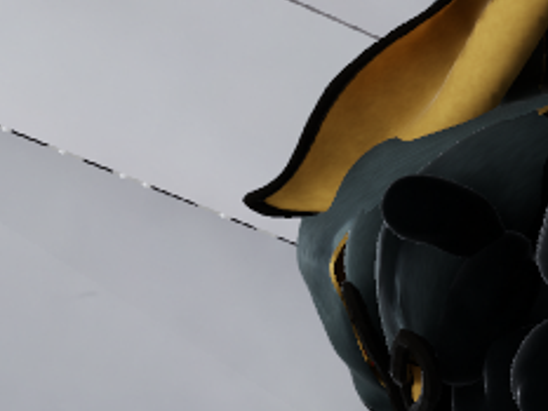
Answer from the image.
Tell me the distance between the camera and the spot at pixel 12,386. Give it in m. Reply in plain English.
Depth: 0.916 m.

Give an estimate of the distance between the spot at pixel 12,386 and the spot at pixel 208,327. Give it in m. Reply in plain English.
It's about 0.234 m.

how far away is the spot at pixel 285,236 from the camera in this shot
Give it in m. Reply in plain English.
Roughly 1.046 m.

Depth reading at the spot at pixel 184,383? Give it in m. Reply in plain English.
I'd say 0.949 m.

Give me the direct distance from the spot at pixel 130,104 to the spot at pixel 469,116. Give it in m. Reply in plain English.
0.662 m or so.

